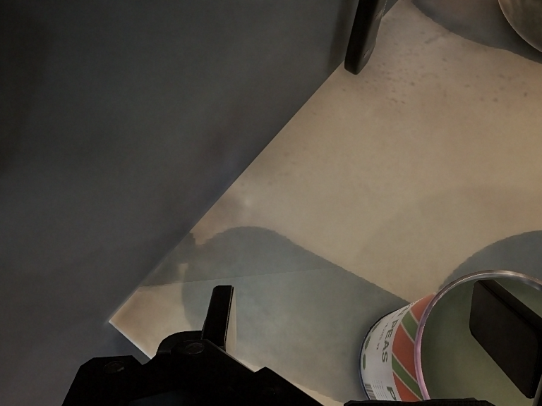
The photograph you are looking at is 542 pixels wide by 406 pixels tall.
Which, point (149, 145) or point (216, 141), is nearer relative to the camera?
point (149, 145)

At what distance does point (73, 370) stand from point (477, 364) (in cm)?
24.3

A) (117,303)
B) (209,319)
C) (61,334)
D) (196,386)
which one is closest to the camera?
(196,386)

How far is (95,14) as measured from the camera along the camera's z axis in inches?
5.01

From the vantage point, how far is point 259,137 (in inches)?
11.96

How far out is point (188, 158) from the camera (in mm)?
234

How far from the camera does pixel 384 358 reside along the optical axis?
0.702 ft

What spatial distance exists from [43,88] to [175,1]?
55 millimetres

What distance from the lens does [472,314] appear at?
15.6 centimetres

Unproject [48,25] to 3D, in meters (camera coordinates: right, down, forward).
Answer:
(-0.060, -0.048, 0.117)

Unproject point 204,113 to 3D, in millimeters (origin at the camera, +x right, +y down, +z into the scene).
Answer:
(-34, -45, 218)

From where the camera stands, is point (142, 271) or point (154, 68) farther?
point (142, 271)

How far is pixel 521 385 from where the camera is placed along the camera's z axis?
4.99 inches

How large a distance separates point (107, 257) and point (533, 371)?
192mm

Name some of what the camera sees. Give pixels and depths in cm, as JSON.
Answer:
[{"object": "slicing knife", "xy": [370, 12], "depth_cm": 26.5}]

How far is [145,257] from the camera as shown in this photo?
26.7cm

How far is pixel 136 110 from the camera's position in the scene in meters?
0.17

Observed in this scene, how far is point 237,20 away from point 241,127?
8.3cm
